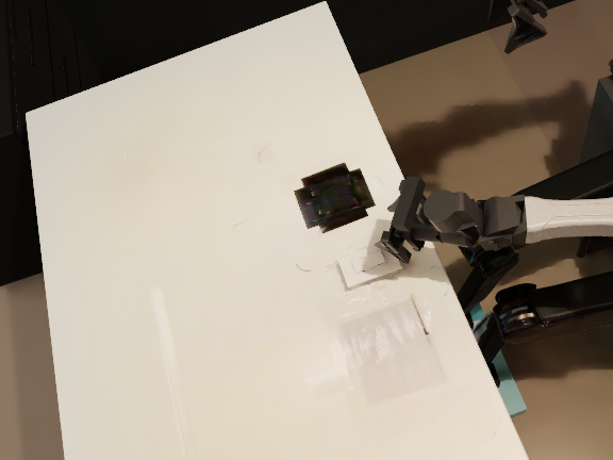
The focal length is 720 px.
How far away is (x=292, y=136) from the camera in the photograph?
5.291 feet

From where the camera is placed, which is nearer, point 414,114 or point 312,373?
point 312,373

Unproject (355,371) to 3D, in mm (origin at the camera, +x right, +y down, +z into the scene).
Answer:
(92, 261, 1333)

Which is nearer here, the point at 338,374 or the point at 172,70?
the point at 338,374

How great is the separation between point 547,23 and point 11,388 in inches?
86.96

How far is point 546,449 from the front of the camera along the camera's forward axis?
1908 millimetres

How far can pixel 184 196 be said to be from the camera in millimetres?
1597

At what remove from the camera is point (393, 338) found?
134.8 centimetres

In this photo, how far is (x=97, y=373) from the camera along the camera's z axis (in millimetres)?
1439

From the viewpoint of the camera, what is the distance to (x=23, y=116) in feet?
6.354

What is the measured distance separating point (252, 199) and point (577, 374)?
3.510 feet

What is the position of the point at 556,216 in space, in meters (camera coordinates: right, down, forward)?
(0.400, -0.021, 1.150)

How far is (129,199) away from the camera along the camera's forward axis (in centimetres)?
162.4

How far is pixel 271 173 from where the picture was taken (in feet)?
5.178

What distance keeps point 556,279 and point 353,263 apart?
96.7cm

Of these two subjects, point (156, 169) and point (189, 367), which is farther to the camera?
point (156, 169)

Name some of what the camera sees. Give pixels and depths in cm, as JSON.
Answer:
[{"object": "white switch rocker", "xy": [359, 265], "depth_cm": 139.9}]

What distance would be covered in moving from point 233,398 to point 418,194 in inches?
20.53
